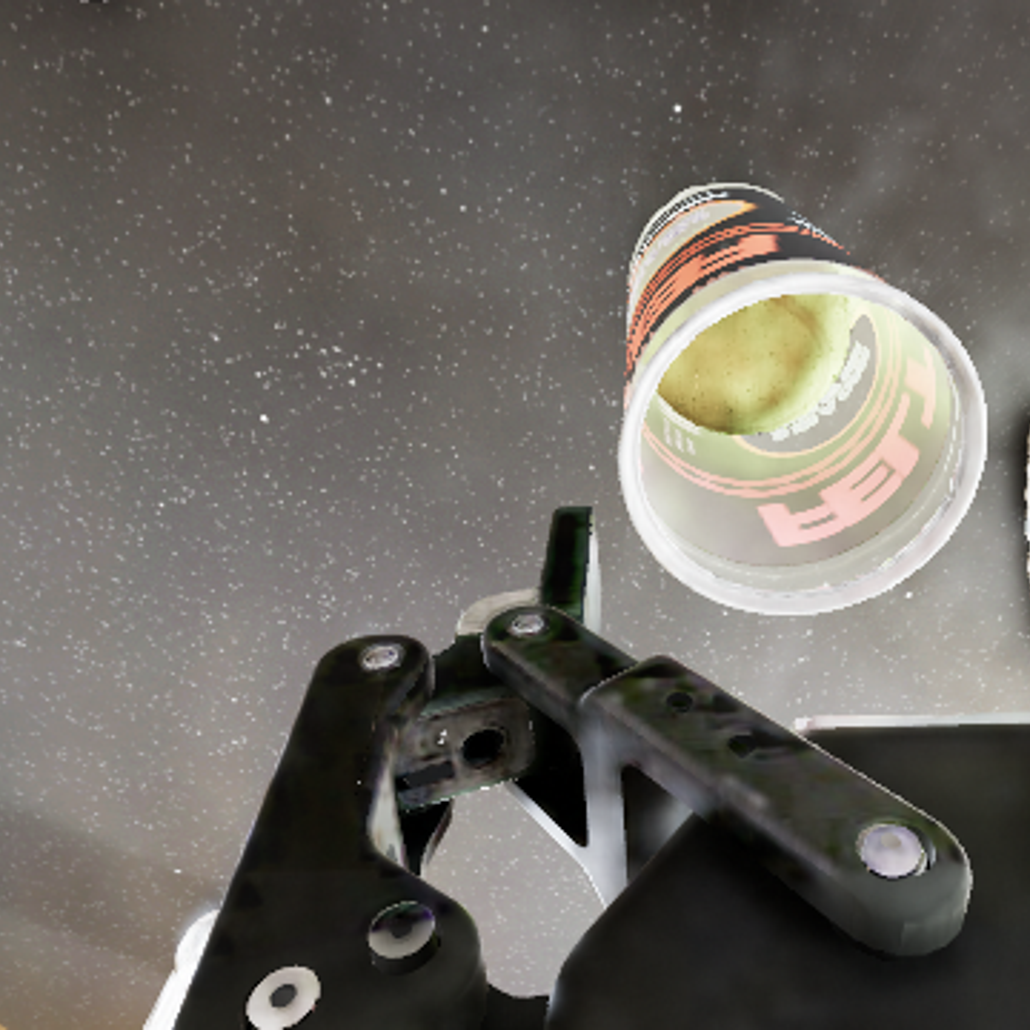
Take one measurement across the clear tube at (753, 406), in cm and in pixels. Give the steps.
Actual span: about 10.1 cm
Edge pixels: (627, 311), (938, 546)
Apparent span = sqrt((938 - 627)^2 + (546 - 311)^2) = 390 px
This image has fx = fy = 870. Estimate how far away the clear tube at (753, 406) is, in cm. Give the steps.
Depth = focal length * actual span / apparent span = 870 * 10.1 / 390 = 22.5 cm
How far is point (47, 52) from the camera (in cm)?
33.9
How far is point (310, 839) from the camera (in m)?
0.082
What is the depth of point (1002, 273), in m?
0.376
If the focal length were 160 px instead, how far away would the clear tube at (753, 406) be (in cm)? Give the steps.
Depth = focal length * actual span / apparent span = 160 * 10.1 / 390 = 4.1 cm
